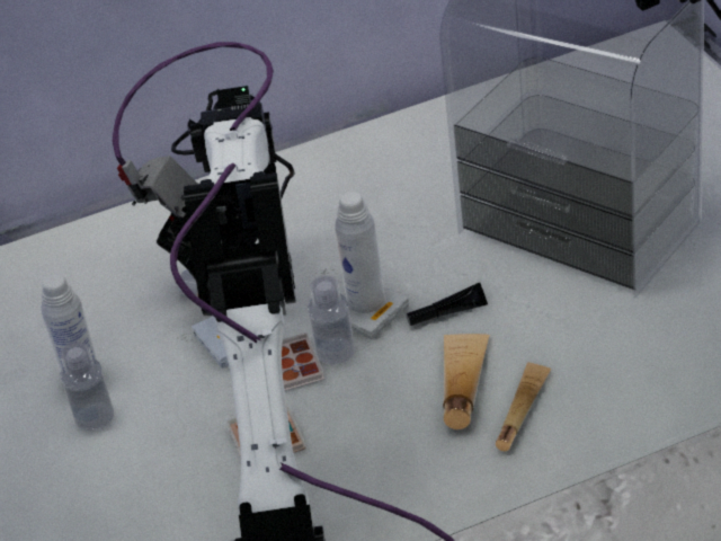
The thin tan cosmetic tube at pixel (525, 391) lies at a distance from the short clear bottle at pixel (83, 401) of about 0.5 metres.
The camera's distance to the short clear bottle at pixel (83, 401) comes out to 1.9 metres.
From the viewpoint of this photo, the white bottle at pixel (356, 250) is 1.9 metres away.
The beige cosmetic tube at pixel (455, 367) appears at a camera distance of 1.9 metres.
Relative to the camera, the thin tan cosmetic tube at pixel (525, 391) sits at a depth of 1.8 metres.
